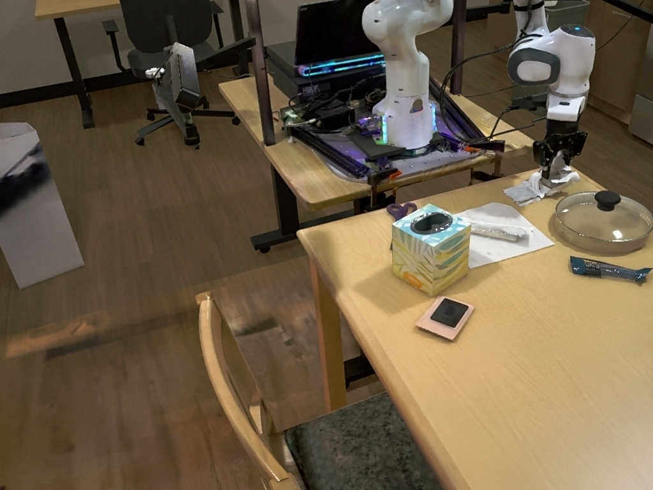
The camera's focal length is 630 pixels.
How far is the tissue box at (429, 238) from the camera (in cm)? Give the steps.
Real size ≈ 18.6 cm
Endpoints: (426, 294), (432, 205)
Size in pixels = √((432 − 426)² + (294 − 205)²) = 89 px
Depth = focal length × real size / size in pixels = 630 × 18.6 / 89 = 131.7 cm
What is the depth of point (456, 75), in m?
2.012
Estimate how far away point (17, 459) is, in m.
1.945
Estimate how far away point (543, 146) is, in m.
1.458
